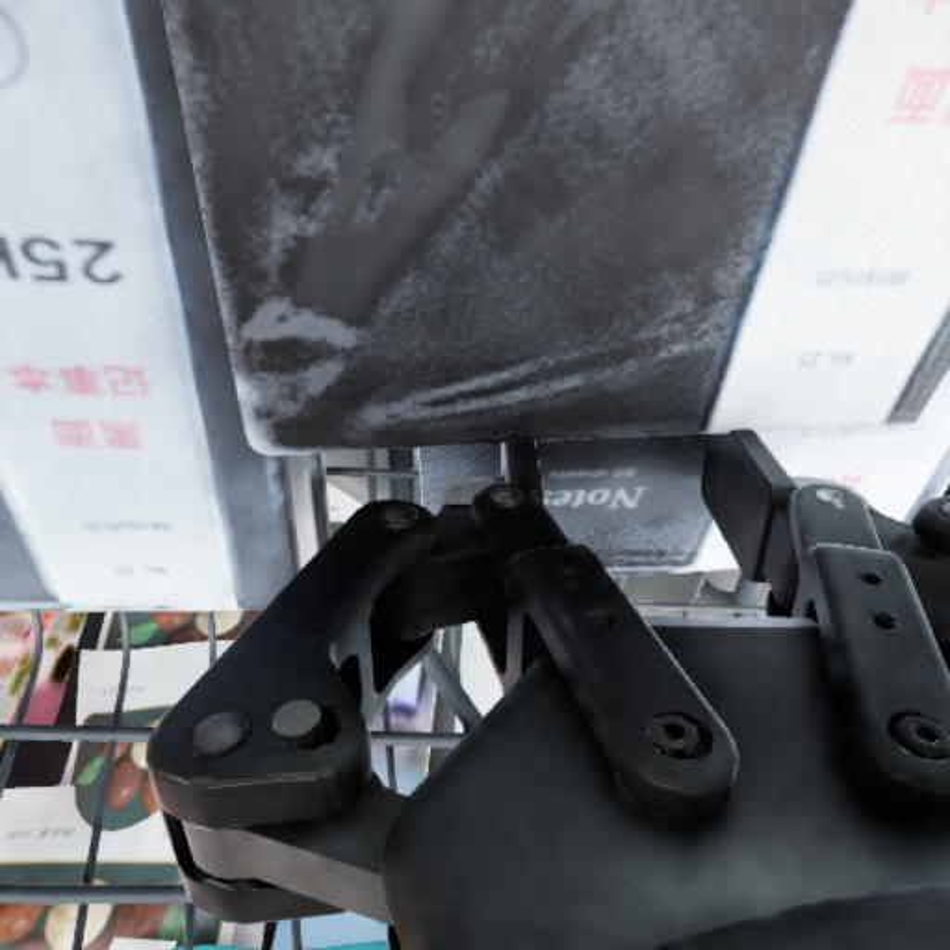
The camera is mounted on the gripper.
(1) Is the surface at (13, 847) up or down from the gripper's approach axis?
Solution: down
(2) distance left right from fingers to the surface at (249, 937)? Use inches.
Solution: left 5.4 inches
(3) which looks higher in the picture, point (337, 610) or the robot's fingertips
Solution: the robot's fingertips
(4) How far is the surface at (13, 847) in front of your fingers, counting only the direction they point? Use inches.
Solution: 1.8 inches
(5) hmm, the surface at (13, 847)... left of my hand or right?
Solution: left
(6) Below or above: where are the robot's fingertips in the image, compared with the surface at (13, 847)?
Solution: above
